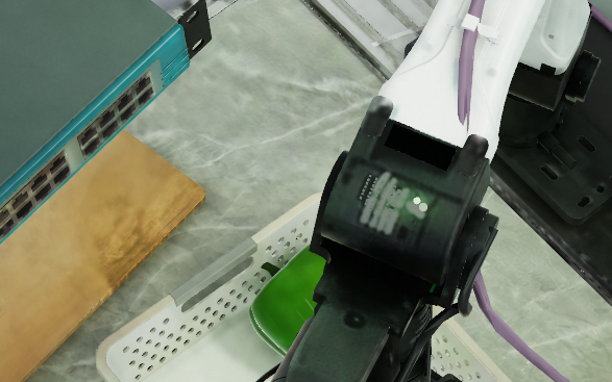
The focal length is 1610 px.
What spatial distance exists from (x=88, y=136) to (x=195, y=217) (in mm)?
333

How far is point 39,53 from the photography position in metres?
0.902

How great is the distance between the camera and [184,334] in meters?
1.145

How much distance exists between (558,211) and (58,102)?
46.9 cm

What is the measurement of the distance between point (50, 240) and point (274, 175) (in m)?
0.179

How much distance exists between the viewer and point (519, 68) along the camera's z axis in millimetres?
1110

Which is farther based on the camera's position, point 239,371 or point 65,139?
point 239,371

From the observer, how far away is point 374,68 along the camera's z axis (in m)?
1.315

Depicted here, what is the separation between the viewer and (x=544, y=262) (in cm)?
121.3

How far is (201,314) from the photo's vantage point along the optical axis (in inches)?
44.95

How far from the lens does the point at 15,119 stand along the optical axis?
884 mm

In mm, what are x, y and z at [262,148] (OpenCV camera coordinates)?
(-34, -33, 1255)

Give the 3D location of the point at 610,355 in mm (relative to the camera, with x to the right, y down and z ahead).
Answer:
(223, 120, 1178)

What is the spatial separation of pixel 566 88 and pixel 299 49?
0.770 ft

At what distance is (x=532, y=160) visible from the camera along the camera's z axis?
1230mm

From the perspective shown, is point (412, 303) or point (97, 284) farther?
point (97, 284)

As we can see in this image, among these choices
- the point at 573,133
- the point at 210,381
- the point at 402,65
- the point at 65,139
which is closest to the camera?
the point at 402,65

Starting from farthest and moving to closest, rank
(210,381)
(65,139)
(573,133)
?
(573,133)
(210,381)
(65,139)

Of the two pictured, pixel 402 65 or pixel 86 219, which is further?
pixel 86 219

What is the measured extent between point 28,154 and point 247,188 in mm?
378

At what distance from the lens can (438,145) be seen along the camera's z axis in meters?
0.796

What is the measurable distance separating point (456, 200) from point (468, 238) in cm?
2.2

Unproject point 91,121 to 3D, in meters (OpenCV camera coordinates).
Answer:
(-0.119, -0.039, 0.890)
